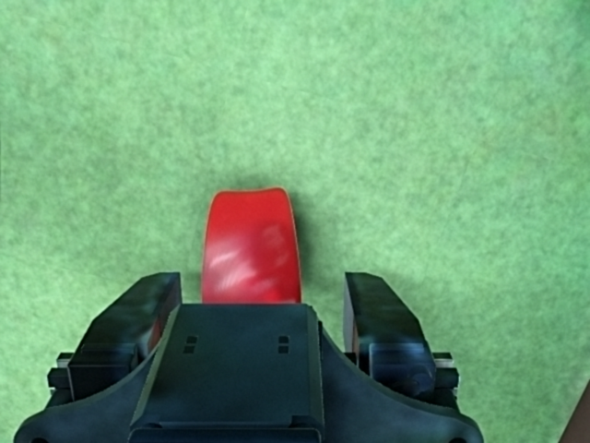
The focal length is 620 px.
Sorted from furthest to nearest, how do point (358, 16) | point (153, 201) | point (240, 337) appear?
point (153, 201), point (358, 16), point (240, 337)

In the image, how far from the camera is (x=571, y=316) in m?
0.219

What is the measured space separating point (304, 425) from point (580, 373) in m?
0.174

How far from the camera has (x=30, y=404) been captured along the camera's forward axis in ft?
0.750

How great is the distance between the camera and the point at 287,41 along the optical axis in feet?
0.597

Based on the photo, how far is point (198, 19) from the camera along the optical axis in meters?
0.179

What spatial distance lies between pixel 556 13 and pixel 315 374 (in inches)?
5.40

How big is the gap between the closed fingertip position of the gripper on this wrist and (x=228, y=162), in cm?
4.4

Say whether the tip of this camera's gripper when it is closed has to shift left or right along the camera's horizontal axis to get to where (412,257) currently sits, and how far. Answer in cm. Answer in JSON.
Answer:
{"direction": "right", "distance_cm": 5.0}

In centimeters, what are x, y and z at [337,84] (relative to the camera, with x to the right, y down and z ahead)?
(1.3, -4.1, 18.7)

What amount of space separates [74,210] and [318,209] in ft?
0.259

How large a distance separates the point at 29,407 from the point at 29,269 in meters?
0.057

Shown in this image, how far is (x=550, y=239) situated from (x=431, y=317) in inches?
1.88

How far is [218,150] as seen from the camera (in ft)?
0.637

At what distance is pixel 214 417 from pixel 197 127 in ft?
0.387

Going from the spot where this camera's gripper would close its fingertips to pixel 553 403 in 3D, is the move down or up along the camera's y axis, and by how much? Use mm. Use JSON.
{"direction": "down", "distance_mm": 45}

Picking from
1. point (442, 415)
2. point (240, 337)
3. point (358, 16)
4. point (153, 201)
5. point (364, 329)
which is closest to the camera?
point (240, 337)

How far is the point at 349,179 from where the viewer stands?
198 millimetres

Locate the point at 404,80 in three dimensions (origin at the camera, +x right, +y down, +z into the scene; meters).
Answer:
(0.033, -0.042, 0.187)

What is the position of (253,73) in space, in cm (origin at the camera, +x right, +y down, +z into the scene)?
(-1.2, -4.4, 18.5)

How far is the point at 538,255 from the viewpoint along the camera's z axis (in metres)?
0.209

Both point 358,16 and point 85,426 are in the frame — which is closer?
point 85,426

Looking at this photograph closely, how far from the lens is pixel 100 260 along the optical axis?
0.208 m

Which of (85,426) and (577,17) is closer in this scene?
(85,426)

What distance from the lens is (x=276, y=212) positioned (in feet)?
0.607

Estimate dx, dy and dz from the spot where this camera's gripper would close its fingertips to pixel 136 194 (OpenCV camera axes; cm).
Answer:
(-4.1, -3.3, 0.3)

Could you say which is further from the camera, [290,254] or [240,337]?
[290,254]
